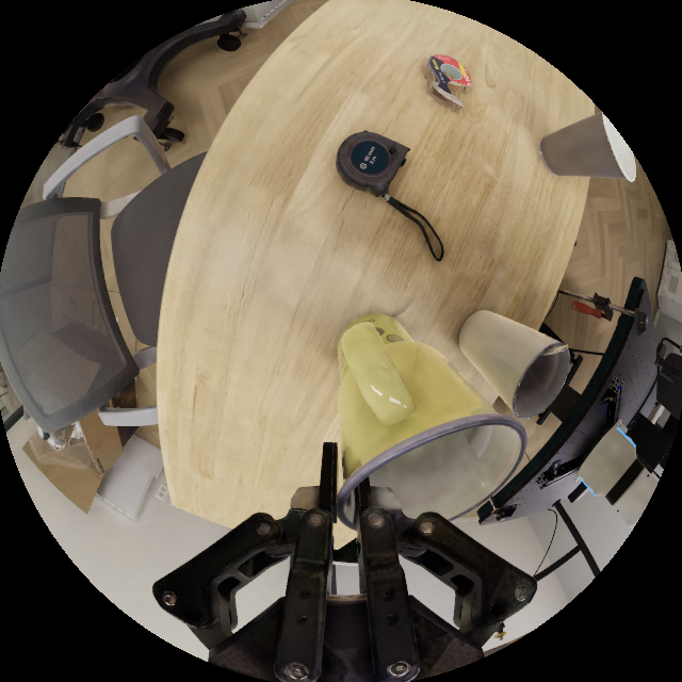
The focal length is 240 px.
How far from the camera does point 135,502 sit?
82.8 cm

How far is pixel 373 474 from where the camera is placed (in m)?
0.14

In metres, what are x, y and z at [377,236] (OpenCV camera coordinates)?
(0.039, -0.110, 0.233)

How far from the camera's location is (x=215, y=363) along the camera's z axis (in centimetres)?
28.0

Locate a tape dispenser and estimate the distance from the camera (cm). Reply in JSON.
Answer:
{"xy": [442, 88], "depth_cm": 14.4}

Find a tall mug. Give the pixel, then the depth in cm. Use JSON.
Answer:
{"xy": [483, 339], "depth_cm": 22.7}

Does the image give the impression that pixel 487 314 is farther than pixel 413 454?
Yes

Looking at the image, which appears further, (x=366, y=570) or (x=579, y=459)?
(x=579, y=459)

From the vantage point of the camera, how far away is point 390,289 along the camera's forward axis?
25.6 centimetres

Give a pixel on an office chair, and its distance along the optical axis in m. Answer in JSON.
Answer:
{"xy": [83, 342], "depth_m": 0.312}

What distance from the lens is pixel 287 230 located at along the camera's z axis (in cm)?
22.6

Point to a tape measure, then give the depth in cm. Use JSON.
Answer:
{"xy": [359, 171], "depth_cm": 17.7}

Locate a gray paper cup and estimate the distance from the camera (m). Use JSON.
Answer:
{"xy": [547, 164], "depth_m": 0.181}

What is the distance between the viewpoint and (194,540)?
885 millimetres

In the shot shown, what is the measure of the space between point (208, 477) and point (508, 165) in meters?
0.72

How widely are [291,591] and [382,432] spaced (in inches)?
2.63

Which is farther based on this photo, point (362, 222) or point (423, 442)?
point (362, 222)

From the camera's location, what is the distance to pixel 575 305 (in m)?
0.39

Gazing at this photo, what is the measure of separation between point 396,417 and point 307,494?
5.0 cm

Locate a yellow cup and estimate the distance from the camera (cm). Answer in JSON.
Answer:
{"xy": [458, 435], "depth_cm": 13.9}

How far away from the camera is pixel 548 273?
0.25 meters

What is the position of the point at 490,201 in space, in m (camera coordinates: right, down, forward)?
(0.182, -0.169, 0.217)

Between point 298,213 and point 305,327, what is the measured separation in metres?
0.13
